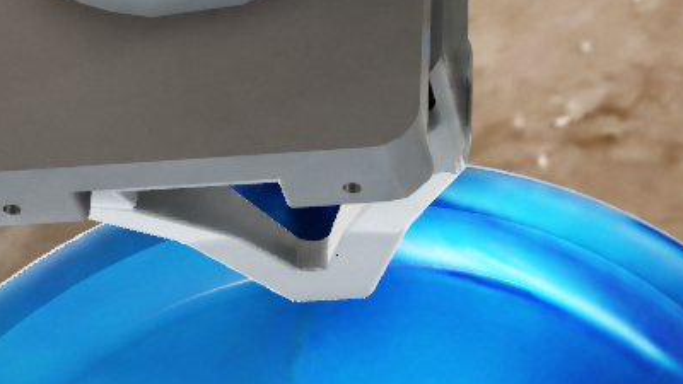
Operator: Depth estimate for the spot at pixel (396, 156), please.
Robot: Its depth is about 30.2 cm.
Operator: what depth is the spot at pixel (14, 176) at
Robot: Estimated at 30.9 cm.
Operator: What's the camera depth reading for the spot at pixel (456, 195)?
Robot: That's 40.0 cm.
Operator: Need the closer of the spot at pixel (70, 343) and the spot at pixel (335, 11) to the camera.
Robot: The nearer one is the spot at pixel (335, 11).
Operator: Length of the straight line joining the spot at pixel (335, 11) and the spot at pixel (70, 343)?
Robot: Around 11.9 cm, point to point.
Operator: Camera-to-spot at pixel (9, 318) range?
Robot: 40.6 cm from the camera.
